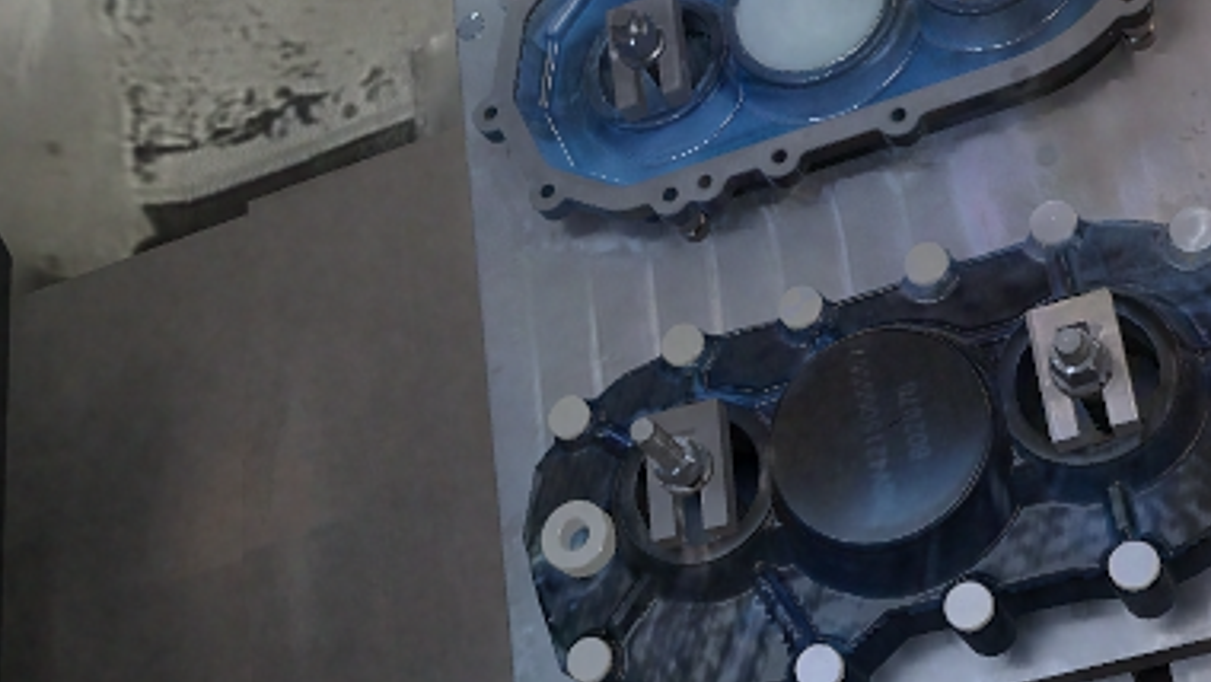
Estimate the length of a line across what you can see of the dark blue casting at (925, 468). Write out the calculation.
Real size ≈ 21.2 cm
Edges: (870, 290), (985, 656)
Size in pixels = √((985 - 870)² + (656 - 290)²) = 384 px
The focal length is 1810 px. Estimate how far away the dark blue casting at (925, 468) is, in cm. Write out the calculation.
Distance from the camera = focal length × real size / size in pixels = 1810 × 21.2 / 384 = 99.9 cm
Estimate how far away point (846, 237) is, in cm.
105.1
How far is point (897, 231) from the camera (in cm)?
104.0
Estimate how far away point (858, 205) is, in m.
1.05
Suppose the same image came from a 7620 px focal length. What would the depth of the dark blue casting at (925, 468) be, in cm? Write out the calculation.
Distance from the camera = focal length × real size / size in pixels = 7620 × 21.2 / 384 = 420.7 cm
